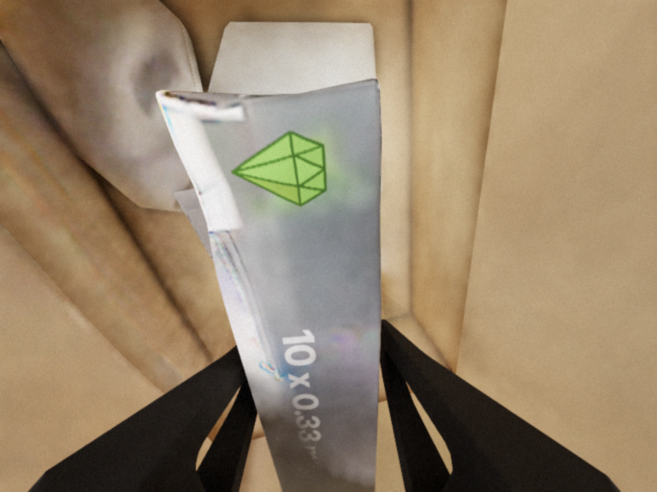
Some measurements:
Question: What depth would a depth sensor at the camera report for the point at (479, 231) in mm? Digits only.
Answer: 136

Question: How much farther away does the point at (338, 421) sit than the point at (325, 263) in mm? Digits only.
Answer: 29

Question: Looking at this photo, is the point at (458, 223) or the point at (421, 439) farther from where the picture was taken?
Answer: point at (458, 223)

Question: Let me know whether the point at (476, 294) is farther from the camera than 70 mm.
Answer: yes

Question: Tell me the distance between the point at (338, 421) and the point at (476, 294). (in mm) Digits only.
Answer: 126

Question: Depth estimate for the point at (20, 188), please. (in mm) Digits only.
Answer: 139

